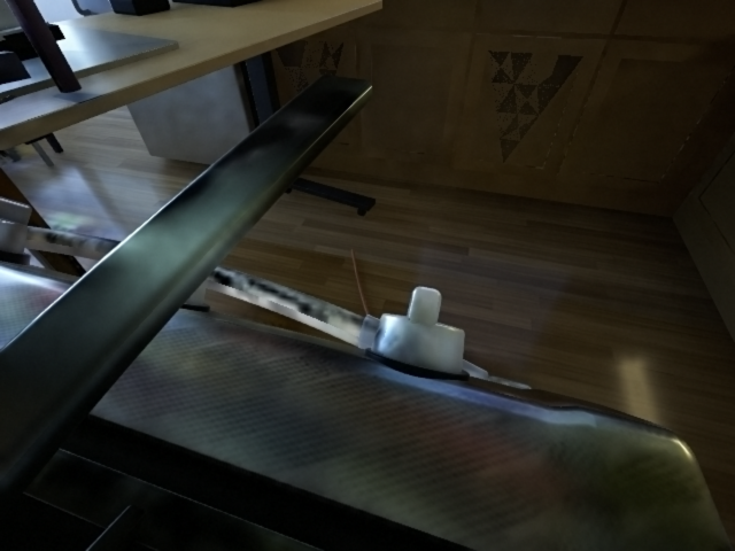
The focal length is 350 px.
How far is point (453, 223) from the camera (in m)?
1.71
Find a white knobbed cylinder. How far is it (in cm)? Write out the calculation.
Location: (431, 344)
Endpoints: (381, 316), (464, 337)
Apparent size = sqrt((464 - 381)^2 + (337 - 316)^2) = 86 px
Actual size: about 3.8 cm
Depth = focal length * actual size / apparent size = 350 * 3.8 / 86 = 15.5 cm
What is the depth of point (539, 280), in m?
1.44
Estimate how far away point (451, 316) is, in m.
1.32
